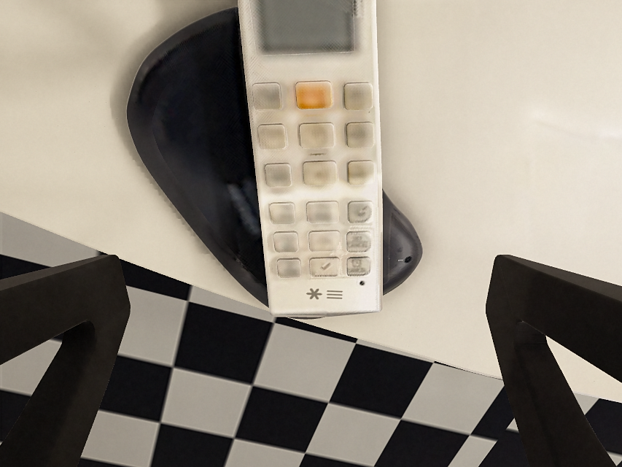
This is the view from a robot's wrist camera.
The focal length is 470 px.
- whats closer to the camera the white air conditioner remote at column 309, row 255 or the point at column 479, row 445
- It looks like the white air conditioner remote at column 309, row 255 is nearer.
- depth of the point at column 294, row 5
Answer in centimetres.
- It's about 13.9 cm away.
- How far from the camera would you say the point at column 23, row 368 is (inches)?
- Roughly 49.9 in from the viewpoint.
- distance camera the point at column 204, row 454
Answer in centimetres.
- It's about 142.0 cm away.
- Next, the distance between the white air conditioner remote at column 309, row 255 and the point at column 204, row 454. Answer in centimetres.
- Roughly 144.0 cm.
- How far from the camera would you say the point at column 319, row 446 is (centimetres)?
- That's 139.3 cm.
